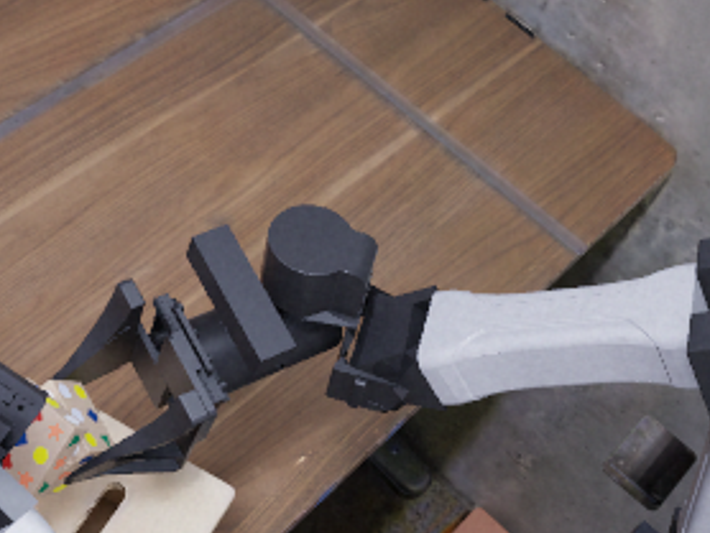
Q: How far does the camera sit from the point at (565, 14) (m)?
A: 1.4 m.
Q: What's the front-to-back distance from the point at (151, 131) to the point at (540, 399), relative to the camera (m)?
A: 0.6 m.
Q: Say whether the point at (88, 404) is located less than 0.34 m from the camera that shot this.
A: No.
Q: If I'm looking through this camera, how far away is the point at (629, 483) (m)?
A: 1.2 m.
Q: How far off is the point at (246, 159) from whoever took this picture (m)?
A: 1.3 m.
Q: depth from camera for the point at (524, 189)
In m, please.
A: 1.3 m.
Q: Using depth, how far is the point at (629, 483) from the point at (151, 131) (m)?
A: 0.6 m.
